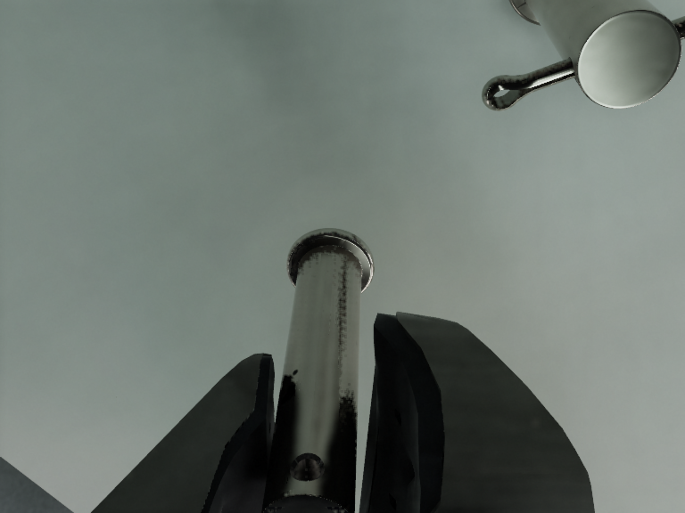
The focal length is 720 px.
Query: How much more must the gripper move forward for its fingers to be level with the silver cotter pin @ (565, 72)?
Result: 1.8 inches forward.
Query: Does the end effector need a leftward or rightward shift to align with the silver cotter pin @ (565, 72)?
Result: Should be right.
